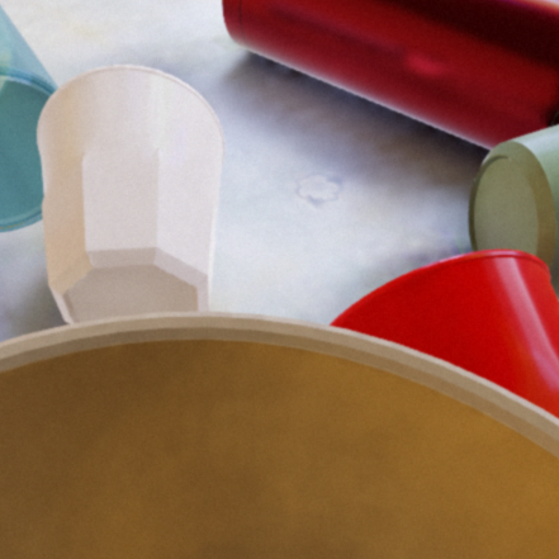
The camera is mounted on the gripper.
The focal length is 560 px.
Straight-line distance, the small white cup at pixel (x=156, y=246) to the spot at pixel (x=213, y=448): 4.1 inches.
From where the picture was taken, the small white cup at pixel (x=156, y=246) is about 5.9 inches away.
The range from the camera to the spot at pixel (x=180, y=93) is 7.3 inches.
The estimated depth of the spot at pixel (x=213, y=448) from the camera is 2.1 inches.
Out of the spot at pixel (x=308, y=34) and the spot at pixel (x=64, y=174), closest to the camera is the spot at pixel (x=64, y=174).
